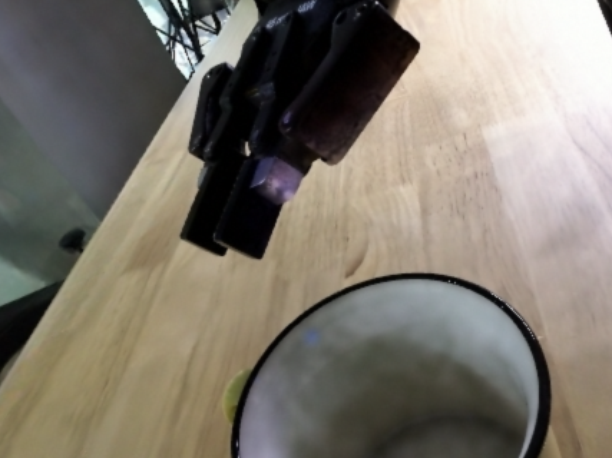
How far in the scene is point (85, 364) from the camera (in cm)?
39.4

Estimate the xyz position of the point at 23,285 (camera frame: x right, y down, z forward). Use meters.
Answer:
(-0.915, 0.183, 1.840)

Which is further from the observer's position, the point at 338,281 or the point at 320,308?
the point at 338,281

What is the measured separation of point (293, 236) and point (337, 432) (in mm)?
200

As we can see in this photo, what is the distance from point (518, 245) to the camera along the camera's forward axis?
0.308m

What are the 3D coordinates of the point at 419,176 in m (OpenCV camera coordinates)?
(0.080, -0.037, 0.398)

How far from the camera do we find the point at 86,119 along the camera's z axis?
1.725 m

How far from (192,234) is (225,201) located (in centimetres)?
2.2

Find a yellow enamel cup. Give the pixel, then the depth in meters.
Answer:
(347, 427), 0.225 meters

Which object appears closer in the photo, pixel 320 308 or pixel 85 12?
pixel 320 308

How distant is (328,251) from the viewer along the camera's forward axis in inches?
14.77

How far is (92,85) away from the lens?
1.801m

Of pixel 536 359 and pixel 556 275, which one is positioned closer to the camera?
pixel 536 359

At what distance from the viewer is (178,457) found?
295 millimetres

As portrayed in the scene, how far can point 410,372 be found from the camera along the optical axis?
22.3 cm

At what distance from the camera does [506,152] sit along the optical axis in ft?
1.235

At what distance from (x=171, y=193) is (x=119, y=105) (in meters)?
1.500

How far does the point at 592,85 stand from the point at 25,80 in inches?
59.44
